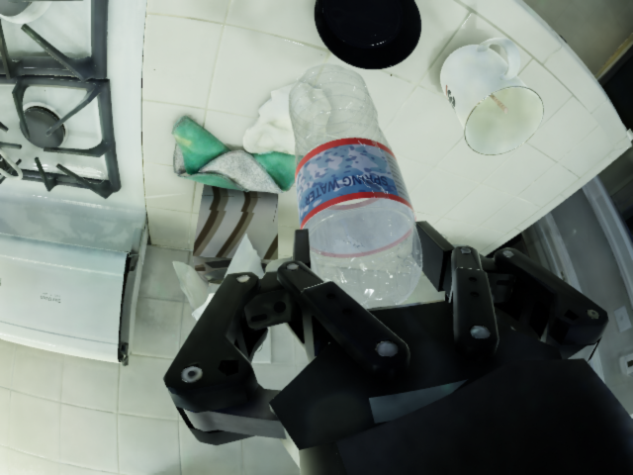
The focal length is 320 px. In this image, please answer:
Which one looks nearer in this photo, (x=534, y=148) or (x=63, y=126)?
(x=63, y=126)

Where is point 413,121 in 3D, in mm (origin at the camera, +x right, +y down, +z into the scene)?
(125, -149, 383)

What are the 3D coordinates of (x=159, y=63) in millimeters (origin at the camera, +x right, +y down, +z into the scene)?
(-167, -184, 281)

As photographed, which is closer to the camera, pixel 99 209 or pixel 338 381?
pixel 338 381

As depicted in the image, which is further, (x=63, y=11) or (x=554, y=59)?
(x=554, y=59)

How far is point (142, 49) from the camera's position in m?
0.264

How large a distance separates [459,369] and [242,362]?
0.181 ft

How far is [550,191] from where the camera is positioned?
0.527 metres

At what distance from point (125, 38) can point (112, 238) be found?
0.354 m

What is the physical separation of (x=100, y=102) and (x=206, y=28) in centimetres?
16.9

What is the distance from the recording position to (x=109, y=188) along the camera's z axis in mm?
444

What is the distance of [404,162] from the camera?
1.480 feet

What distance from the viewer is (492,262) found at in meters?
0.124

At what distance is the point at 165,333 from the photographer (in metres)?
0.528

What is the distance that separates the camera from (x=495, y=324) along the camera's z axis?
0.077 meters

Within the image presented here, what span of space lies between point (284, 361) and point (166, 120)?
1.535ft

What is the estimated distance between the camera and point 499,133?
29.8 centimetres

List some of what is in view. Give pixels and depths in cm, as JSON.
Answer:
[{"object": "green grey cloth", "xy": [193, 138], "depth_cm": 36.5}, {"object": "white mug", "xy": [477, 84], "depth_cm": 24.6}, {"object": "stove burner grate", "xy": [51, 181], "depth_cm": 40.0}]
